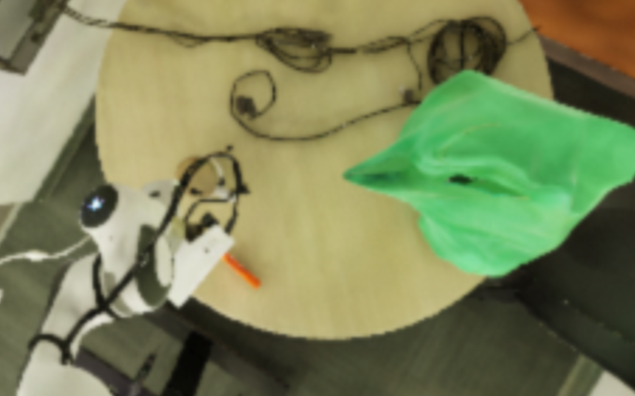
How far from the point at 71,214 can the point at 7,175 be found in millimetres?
416

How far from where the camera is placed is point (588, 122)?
87.6cm

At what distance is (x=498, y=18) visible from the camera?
114.4cm

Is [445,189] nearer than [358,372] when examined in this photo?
Yes

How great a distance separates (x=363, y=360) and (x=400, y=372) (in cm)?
11.1

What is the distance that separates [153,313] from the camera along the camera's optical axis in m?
1.77

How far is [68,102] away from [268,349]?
1.02 metres

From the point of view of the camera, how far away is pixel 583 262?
48.30 inches

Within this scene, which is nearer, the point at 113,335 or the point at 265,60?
the point at 265,60

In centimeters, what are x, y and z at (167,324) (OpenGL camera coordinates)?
(-50.7, -40.5, -178.1)

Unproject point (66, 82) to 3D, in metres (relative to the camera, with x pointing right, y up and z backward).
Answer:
(-0.732, 0.327, -1.417)

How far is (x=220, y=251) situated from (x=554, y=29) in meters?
1.35

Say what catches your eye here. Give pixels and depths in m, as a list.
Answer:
- green bag [554, 164]: 0.845 m
- black cables [318, 35]: 1.051 m

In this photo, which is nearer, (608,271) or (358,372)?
(608,271)

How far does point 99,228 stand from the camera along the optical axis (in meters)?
0.70

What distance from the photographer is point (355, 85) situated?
44.20 inches

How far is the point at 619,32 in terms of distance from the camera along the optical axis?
1.61 meters

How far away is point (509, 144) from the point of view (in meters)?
0.81
